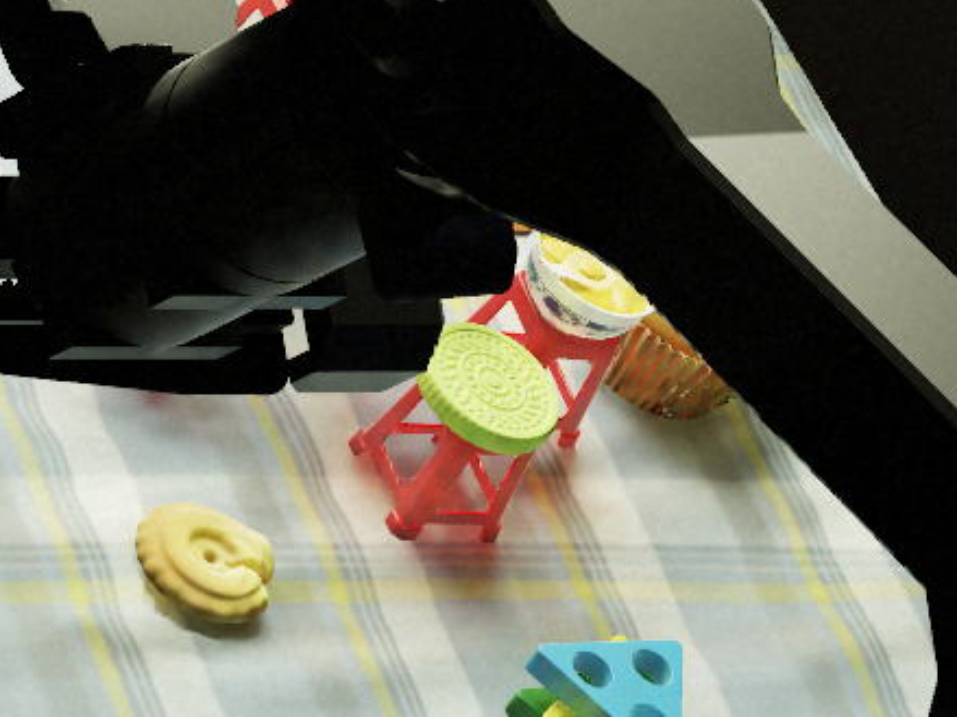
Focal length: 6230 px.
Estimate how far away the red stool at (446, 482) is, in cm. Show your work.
Physical size ≈ 4.9 cm
Edges: (355, 432), (503, 514)
Size in pixels = √((503 - 355)² + (514 - 432)²) = 169 px
Distance from the camera = focal length × physical size / size in pixels = 6230 × 4.9 / 169 = 180.6 cm
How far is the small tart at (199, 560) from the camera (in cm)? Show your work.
Physical size ≈ 4.1 cm
Edges: (137, 529), (267, 594)
Size in pixels = √((267 - 137)² + (594 - 529)²) = 145 px
Distance from the camera = focal length × physical size / size in pixels = 6230 × 4.1 / 145 = 176.2 cm
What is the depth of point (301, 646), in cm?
173.2
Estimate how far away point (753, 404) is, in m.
1.249
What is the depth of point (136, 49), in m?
1.398
